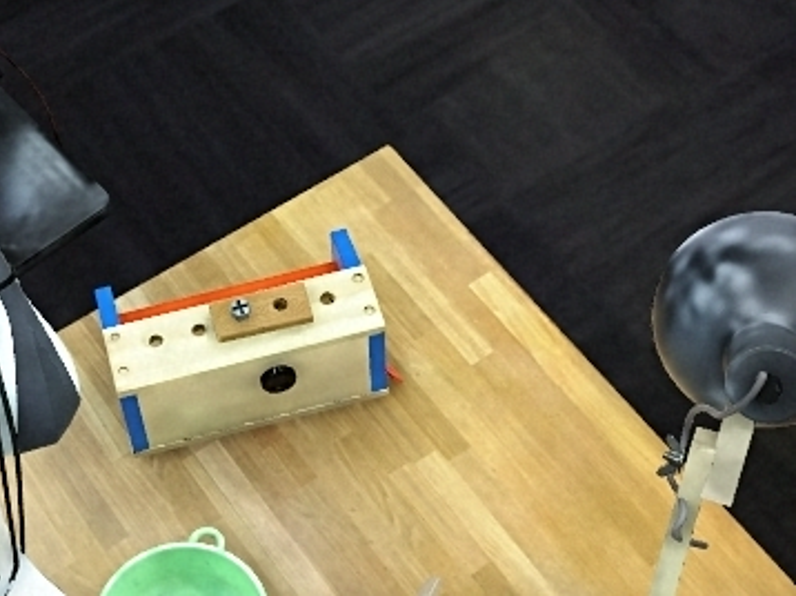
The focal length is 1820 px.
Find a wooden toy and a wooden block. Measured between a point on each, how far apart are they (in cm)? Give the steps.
Wooden toy: pixel (261, 383), depth: about 165.6 cm
Wooden block: pixel (263, 308), depth: about 165.2 cm
Gap in the image plane: about 6.9 cm
Depth gap = 165.6 - 165.2 = 0.4 cm
Straight-line distance = sqrt(gap in the image plane^2 + depth gap^2) = sqrt(6.9^2 + 0.4^2) = 6.9 cm
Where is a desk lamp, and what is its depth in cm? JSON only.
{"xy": [748, 332], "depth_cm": 119.0}
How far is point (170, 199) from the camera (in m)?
2.862
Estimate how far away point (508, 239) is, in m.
2.759
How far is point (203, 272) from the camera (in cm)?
184.2
